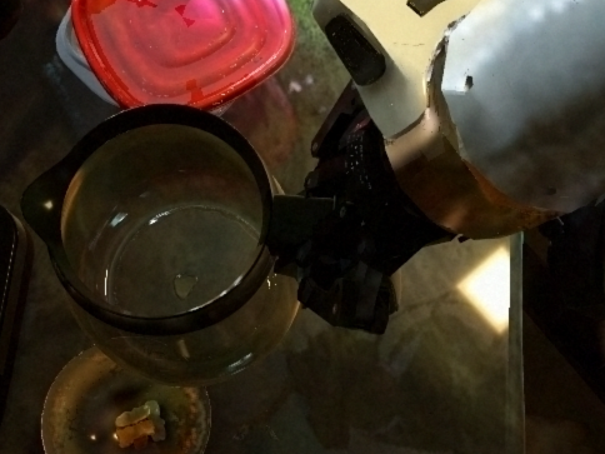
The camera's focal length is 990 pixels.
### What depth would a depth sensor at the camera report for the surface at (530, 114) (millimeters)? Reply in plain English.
About 325 mm from the camera.

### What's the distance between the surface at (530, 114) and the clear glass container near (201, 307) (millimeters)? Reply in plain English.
The distance is about 252 mm.

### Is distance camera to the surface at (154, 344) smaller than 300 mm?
no

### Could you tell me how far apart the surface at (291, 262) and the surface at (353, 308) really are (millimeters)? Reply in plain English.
81 mm

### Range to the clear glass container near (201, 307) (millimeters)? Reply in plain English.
The depth is 527 mm.

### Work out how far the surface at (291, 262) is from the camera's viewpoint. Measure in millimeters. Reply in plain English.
Estimated at 545 mm.

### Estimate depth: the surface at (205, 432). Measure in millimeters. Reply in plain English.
The depth is 729 mm.

